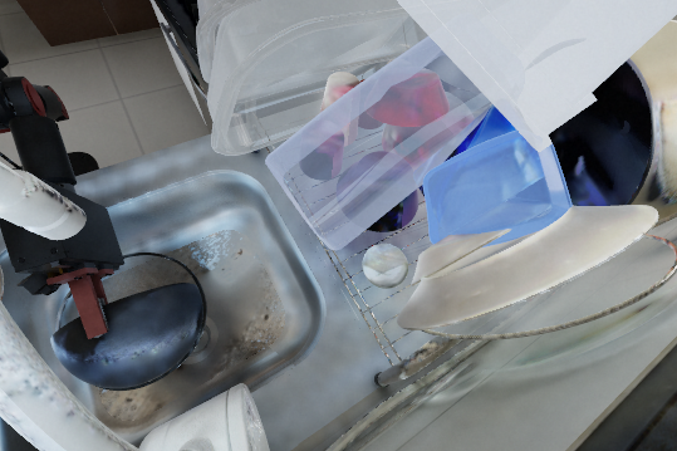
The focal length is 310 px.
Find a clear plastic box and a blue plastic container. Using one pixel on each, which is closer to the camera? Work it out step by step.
Clear plastic box: pixel (384, 167), depth ≈ 32.9 cm
Blue plastic container: pixel (528, 189), depth ≈ 28.9 cm
Compare the depths: 28.9 < 32.9
Closer: blue plastic container
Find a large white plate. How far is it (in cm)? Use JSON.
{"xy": [595, 234], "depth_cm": 23.6}
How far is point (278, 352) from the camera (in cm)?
54.0
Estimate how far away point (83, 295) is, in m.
0.353
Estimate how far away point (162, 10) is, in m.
0.740
